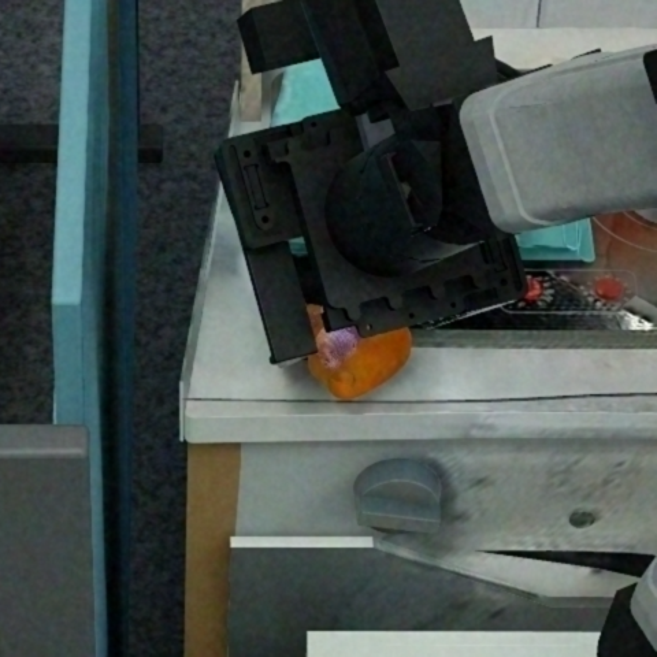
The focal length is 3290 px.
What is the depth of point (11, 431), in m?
1.346
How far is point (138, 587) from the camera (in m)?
2.293
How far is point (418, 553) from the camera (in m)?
1.611
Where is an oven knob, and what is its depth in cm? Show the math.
Position in the image: (397, 485)
Endpoints: (354, 496), (440, 496)
Apparent span = 440 - 354 = 86 px
Physical span ~ 4.1 cm
Depth = focal length * physical span / apparent span = 3290 * 4.1 / 86 = 156.8 cm
